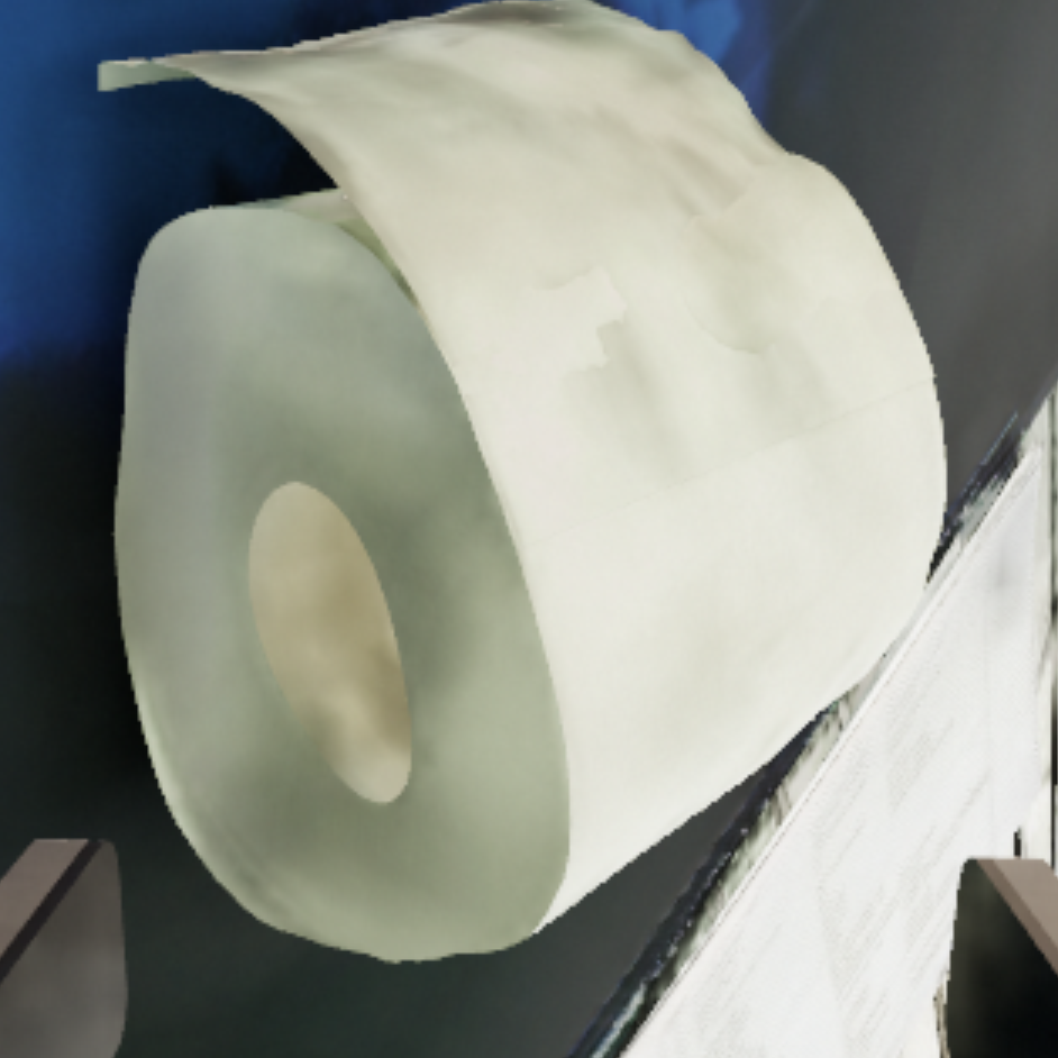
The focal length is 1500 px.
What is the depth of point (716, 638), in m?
0.213
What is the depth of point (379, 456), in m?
0.193
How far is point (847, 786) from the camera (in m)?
0.491
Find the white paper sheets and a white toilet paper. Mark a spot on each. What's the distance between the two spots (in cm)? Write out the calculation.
White paper sheets: at (786, 955), depth ≈ 50.3 cm
White toilet paper: at (658, 523), depth ≈ 20.2 cm
Gap across the image ≈ 12.8 cm
Depth gap = 50.3 - 20.2 = 30.1 cm
Straight-line distance = √(gap across the image² + depth gap²) = √(12.8² + 30.1²) = 32.7 cm
